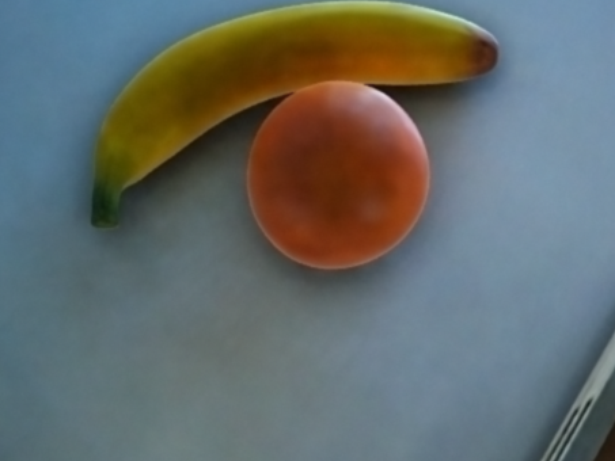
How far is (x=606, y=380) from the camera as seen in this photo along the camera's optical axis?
0.311m

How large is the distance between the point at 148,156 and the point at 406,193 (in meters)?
0.113

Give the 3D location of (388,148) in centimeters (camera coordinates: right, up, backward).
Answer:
(2.9, 2.9, -32.6)

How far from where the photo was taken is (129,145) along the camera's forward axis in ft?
1.229

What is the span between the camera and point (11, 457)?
14.43 inches

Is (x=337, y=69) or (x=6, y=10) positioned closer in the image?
(x=337, y=69)

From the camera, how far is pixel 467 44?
0.384 metres

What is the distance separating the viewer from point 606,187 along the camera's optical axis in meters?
0.389

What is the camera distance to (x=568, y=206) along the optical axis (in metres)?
0.387

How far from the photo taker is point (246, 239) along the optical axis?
0.391 meters

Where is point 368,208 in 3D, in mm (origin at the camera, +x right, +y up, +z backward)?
(22, 8, -325)

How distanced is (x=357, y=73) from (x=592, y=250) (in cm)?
12.4

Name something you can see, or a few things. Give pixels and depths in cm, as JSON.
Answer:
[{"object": "orange", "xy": [360, 157], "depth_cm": 32.2}, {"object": "yellow banana", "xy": [253, 49], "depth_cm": 37.5}]

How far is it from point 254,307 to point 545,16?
7.43 inches

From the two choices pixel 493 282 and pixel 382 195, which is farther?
pixel 493 282

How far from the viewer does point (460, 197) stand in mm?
391

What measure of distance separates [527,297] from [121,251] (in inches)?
6.75

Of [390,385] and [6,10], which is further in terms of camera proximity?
[6,10]
